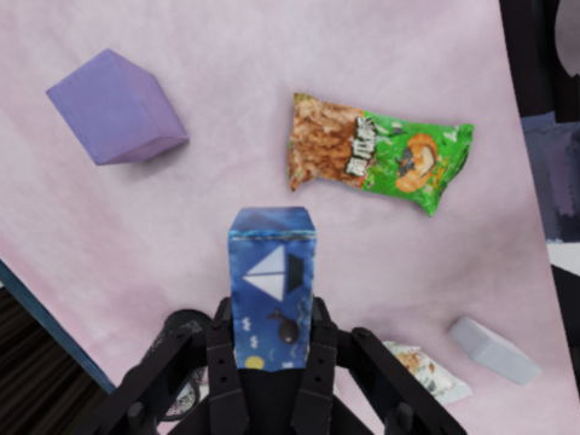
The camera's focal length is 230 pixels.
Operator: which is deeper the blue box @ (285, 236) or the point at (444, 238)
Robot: point at (444, 238)
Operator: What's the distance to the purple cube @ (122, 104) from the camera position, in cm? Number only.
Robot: 18.1
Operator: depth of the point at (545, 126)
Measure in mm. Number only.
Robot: 439
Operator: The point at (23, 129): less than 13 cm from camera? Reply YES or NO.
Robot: NO.
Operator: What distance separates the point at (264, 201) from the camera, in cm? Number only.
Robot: 28.6
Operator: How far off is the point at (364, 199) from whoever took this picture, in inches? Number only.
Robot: 11.5
